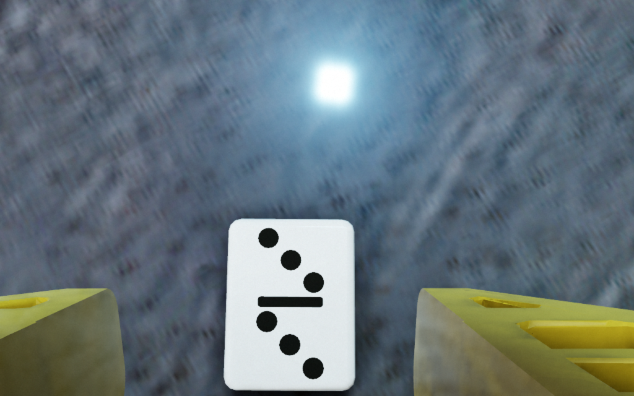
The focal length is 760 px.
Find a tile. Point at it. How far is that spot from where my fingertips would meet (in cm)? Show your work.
Where the fingertips would meet: at (268, 337), depth ≈ 8.8 cm
Tile: at (273, 305), depth ≈ 12.8 cm
Forward = object depth - fingertip depth = 12.8 - 8.8 = 4.0 cm
Right of the fingertips ≈ -0.2 cm
Down from the fingertips ≈ 0.2 cm
Total distance = √(forward² + right² + down²) = √(4.0² + (-0.2)² + 0.2²) = 4.0 cm
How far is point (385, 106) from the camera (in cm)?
15.1
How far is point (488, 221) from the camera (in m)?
0.145
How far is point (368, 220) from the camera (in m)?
0.145
